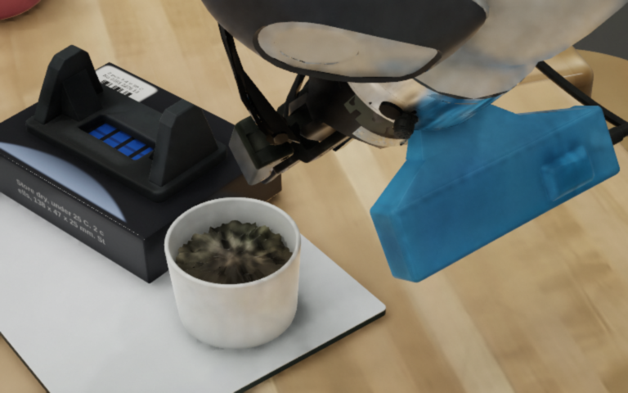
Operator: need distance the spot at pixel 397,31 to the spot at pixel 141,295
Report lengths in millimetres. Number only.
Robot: 398
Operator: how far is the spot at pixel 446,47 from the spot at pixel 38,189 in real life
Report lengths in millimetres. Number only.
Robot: 452
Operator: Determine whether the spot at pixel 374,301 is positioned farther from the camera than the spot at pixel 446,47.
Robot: Yes
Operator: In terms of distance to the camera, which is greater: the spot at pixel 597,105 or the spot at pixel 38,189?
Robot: spot at pixel 38,189
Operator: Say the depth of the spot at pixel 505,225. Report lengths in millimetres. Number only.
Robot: 641
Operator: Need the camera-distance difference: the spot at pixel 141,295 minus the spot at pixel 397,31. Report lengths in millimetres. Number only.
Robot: 351
